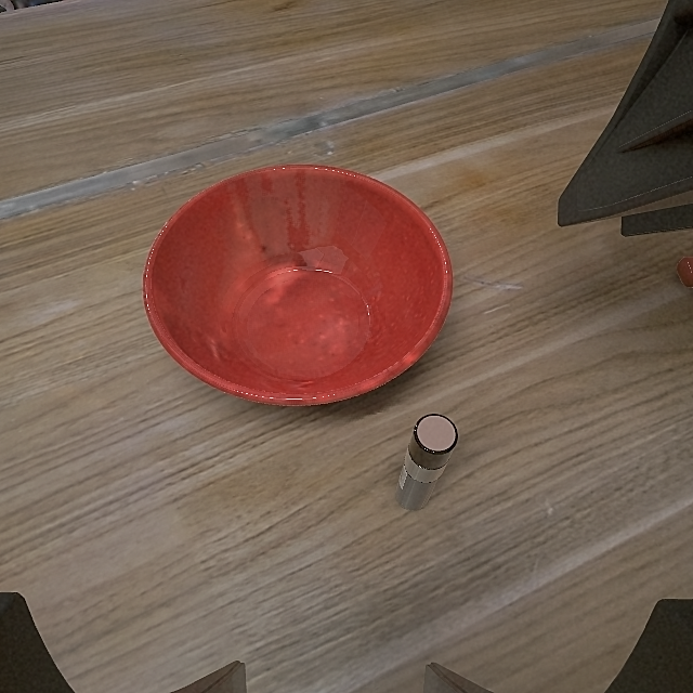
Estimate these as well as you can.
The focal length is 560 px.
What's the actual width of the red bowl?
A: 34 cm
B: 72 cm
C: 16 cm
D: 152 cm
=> C
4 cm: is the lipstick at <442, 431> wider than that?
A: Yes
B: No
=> B
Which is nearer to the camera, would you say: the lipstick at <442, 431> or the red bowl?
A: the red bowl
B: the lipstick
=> B
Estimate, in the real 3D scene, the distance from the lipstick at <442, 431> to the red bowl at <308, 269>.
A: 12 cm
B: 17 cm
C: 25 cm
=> B
